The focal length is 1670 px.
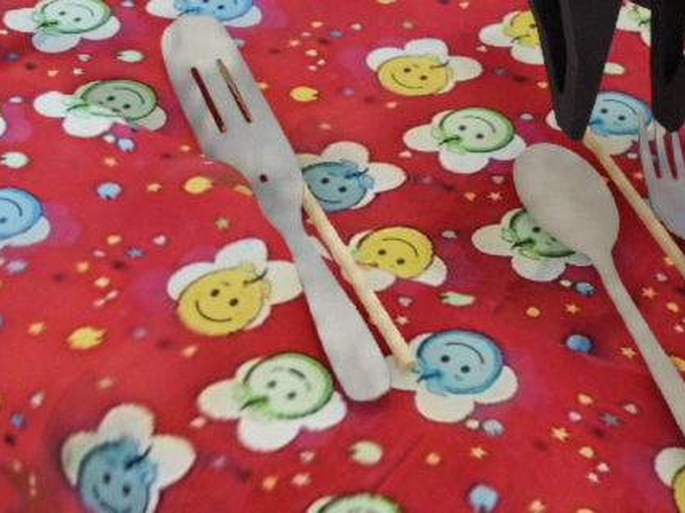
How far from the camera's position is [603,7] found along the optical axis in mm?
478

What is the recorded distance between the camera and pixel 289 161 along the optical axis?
582 mm

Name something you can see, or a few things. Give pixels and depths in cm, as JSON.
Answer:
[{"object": "metal fork", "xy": [674, 197], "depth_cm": 59.1}, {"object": "spoon", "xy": [570, 199], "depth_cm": 57.4}, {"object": "grey utensil", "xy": [278, 204], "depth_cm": 56.1}]

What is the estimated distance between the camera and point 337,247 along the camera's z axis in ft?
1.817

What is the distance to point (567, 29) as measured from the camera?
49.1 centimetres

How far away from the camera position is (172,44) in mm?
624

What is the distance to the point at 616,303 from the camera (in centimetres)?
54.9

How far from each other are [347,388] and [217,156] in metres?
0.118

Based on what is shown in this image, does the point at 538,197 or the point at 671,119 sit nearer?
the point at 671,119

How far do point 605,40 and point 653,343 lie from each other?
0.104 metres

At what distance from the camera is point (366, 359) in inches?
20.16

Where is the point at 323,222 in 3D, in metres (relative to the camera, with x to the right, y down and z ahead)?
(-0.006, -0.012, 0.563)

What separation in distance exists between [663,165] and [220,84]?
163mm

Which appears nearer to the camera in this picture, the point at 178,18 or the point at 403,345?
the point at 403,345

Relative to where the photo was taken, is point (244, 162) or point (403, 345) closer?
point (403, 345)

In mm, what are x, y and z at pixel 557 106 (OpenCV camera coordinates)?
(68, -47, 528)

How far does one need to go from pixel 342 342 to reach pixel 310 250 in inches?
1.59

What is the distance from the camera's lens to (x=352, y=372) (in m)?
0.510
